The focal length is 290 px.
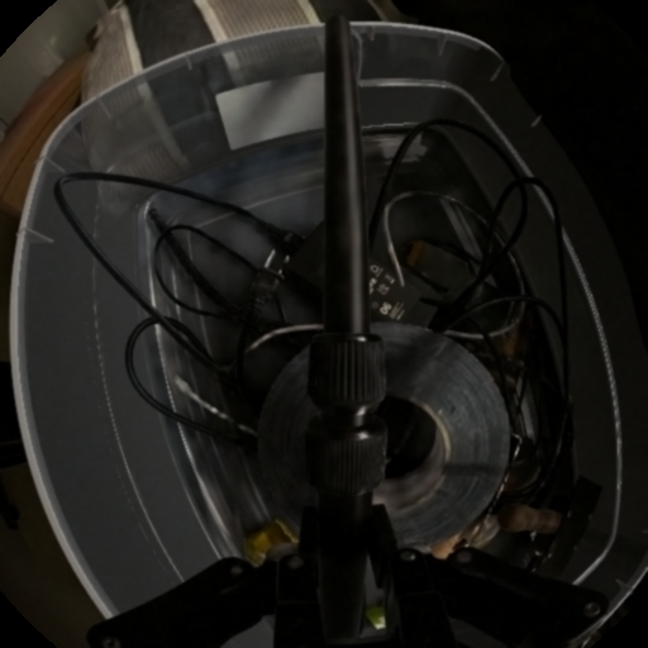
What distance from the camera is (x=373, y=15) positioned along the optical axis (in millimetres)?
167

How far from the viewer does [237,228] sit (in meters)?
0.243

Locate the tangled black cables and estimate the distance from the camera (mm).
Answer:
(409, 298), 202 mm

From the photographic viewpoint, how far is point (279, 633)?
1.47 inches

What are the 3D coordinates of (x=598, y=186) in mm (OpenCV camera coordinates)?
(203, -102, 127)

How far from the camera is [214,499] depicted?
193 mm

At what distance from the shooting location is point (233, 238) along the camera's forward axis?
241 mm

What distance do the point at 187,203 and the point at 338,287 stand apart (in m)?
0.220

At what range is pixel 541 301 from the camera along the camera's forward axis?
0.186m

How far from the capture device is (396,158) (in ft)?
0.535

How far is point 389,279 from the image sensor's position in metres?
0.205

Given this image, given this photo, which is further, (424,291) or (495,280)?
(495,280)

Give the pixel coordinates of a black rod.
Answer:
[342,430]

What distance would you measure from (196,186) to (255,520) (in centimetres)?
30.8

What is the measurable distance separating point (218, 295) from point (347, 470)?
0.577ft

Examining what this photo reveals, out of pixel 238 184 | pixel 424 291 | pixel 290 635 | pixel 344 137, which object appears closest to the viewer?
pixel 290 635

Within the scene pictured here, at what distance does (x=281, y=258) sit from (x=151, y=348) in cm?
13.3

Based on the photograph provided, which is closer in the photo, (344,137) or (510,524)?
(344,137)

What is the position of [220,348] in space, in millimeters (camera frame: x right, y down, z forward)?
(-83, 20, 223)
